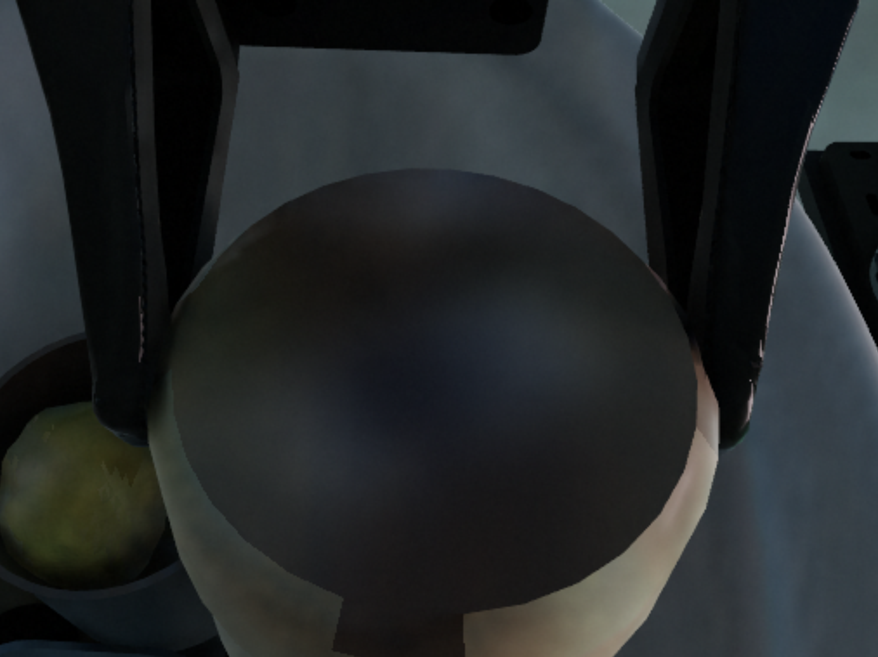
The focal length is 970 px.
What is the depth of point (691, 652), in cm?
21.8
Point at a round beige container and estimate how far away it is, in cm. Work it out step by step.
Location: (408, 484)
Endpoints: (152, 458), (717, 458)
Apparent span = 717 - 152 = 565 px
True span ≈ 5.6 cm
Depth = focal length * true span / apparent span = 970 * 5.6 / 565 = 9.6 cm
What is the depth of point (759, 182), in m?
0.10
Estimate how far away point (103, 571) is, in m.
0.27
